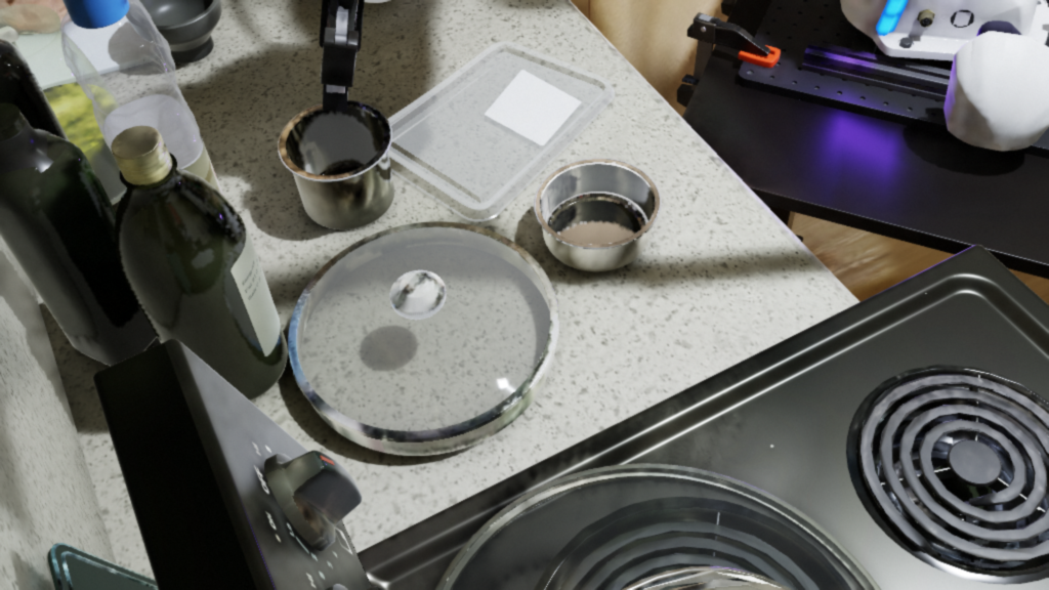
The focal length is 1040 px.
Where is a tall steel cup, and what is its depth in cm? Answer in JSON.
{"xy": [331, 167], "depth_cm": 100.5}
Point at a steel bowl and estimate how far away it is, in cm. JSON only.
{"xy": [624, 204], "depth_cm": 95.8}
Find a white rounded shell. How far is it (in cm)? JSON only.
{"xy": [1002, 85], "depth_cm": 100.7}
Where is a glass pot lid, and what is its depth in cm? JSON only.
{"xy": [397, 378], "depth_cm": 80.4}
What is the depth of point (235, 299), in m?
0.753
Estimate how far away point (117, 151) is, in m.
0.666
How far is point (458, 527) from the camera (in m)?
0.709
